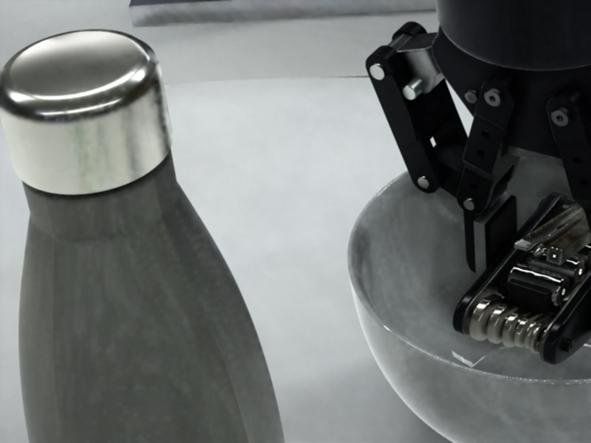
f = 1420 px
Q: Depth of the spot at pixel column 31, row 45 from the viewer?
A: 33.3 centimetres
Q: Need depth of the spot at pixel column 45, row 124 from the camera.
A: 31.2 centimetres
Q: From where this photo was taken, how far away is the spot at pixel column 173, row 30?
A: 88.1 centimetres
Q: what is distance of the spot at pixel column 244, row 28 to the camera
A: 87.4 centimetres
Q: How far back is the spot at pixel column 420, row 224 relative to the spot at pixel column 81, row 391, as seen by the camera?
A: 24.1 centimetres
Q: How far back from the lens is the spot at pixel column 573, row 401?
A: 47.5 centimetres
